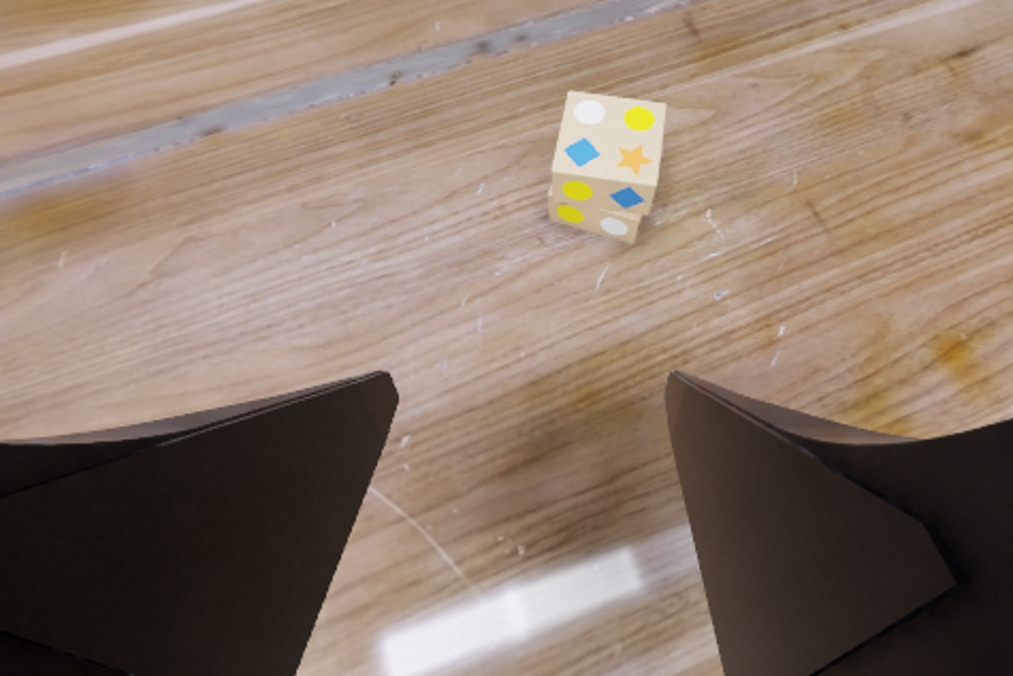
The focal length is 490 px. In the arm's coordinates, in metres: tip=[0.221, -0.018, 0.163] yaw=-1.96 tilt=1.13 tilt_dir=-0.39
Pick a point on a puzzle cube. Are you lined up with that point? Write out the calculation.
Puzzle cube: pixel (600, 154)
Spot straight below the gripper: (547, 437)
Gap right in the picture: about 0.025 m
Gap up in the picture: about 0.125 m
Picture right, in the arm's axes = (cos(yaw), sin(yaw)) = (cos(-1.96), sin(-1.96)) = (-0.379, -0.925)
Picture up, in the arm's axes = (-sin(yaw), cos(yaw)) = (0.925, -0.379)
Move = gap right * picture right + gap up * picture up = 0.025 * (-0.379, -0.925) + 0.125 * (0.925, -0.379) = (0.106, -0.071) m
Target = tip + move = (0.221, -0.018) + (0.106, -0.071) = (0.327, -0.089) m
Length of the move = sqrt(0.106^2 + (-0.071)^2) = 0.128 m
Lined up (within 0.02 m)? 0.128 >= 0.02, so no
